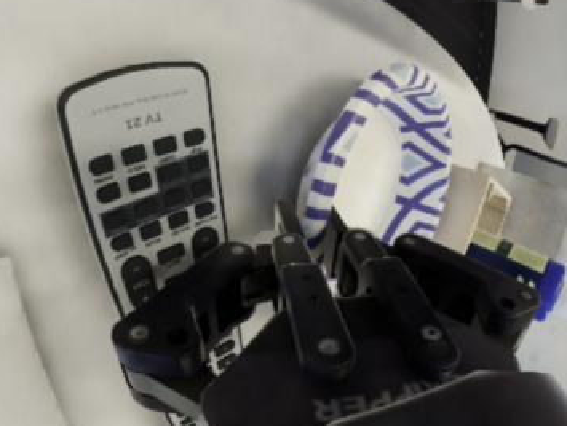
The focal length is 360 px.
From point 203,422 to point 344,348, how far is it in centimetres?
3.4

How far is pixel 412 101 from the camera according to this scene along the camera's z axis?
19.2cm

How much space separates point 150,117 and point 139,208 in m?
0.028

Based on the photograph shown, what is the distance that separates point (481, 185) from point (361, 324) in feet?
0.637

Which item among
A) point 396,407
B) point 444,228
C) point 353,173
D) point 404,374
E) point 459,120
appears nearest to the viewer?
point 396,407

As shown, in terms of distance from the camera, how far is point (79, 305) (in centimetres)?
12.2

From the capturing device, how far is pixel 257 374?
7.4 cm

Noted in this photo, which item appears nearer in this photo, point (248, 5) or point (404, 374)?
point (404, 374)

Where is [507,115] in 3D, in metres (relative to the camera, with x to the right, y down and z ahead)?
(0.722, -0.303, 0.965)

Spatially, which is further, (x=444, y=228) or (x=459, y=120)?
(x=459, y=120)

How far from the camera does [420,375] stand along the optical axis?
0.235ft

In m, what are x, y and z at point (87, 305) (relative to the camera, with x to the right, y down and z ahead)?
(-0.078, 0.038, 0.125)

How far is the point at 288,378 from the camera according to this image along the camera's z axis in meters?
0.072

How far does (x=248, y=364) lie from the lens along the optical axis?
0.076 metres

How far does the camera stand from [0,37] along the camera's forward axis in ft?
0.242

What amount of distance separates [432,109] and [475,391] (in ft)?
0.625

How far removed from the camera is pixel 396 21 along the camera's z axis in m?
0.200

